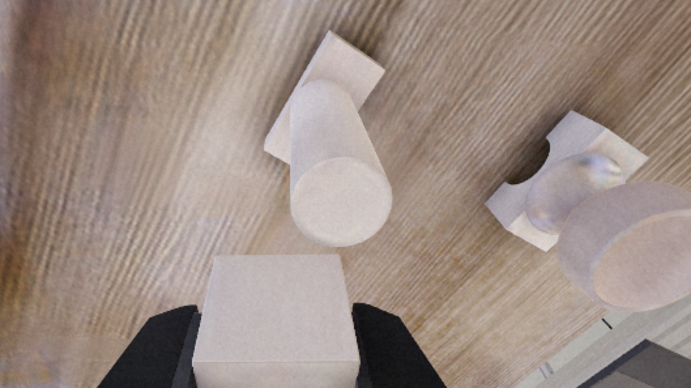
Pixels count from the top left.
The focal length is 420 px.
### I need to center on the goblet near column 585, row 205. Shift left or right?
Right.

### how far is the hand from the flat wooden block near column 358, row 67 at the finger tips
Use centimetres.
13.8 centimetres.

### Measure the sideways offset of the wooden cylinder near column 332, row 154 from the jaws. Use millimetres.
15 millimetres right.

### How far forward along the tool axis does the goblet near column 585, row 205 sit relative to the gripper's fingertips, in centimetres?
7.5 centimetres.

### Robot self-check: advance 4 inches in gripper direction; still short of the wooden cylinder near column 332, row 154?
No.

